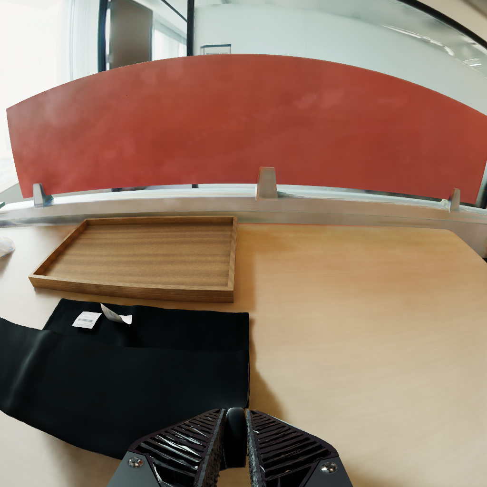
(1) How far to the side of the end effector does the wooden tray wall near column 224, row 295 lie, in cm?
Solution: 2.3 centimetres to the left
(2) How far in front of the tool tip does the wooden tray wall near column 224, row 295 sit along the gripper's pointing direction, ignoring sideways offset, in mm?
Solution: 238 millimetres
